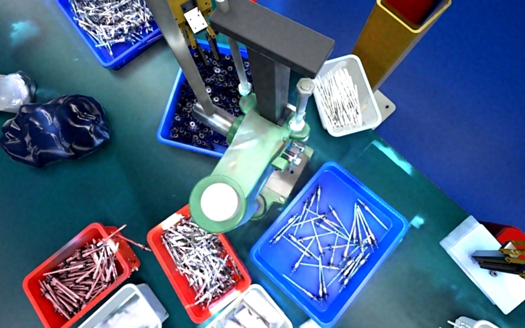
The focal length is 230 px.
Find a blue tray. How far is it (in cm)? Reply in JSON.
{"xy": [286, 254], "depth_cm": 55.2}
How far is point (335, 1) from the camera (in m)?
1.546
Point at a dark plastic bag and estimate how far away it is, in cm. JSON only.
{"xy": [58, 139], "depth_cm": 59.0}
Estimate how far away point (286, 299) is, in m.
0.537
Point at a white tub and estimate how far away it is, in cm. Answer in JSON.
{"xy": [224, 312], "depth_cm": 48.0}
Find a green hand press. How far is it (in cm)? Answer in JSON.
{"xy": [255, 147], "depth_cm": 24.2}
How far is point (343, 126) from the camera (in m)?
0.571
